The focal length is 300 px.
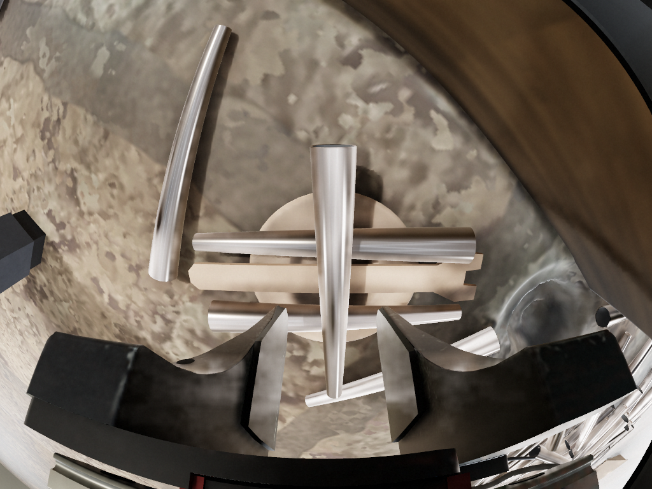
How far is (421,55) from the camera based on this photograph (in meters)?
0.132

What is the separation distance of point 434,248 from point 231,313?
4.79 inches

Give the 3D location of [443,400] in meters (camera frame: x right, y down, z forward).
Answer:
(0.028, 0.038, 0.063)

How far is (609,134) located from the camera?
0.060 metres

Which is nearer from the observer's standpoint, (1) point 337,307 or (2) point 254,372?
(2) point 254,372

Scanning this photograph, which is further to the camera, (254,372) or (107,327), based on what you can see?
(107,327)

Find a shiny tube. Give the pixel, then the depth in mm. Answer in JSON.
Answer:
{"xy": [336, 273], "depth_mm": 145}

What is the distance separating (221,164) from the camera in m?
0.168

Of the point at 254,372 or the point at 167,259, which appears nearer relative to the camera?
the point at 254,372

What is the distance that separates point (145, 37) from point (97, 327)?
246 millimetres

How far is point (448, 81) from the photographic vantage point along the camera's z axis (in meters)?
0.134

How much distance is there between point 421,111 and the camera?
0.501 ft

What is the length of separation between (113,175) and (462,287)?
24.3 cm

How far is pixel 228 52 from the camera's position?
143 millimetres

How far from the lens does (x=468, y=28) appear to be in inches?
3.19

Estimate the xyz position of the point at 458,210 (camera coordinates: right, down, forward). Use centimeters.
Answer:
(8.0, -2.1, 17.3)

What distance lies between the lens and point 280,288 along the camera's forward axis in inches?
7.08

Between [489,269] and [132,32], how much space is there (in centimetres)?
28.6
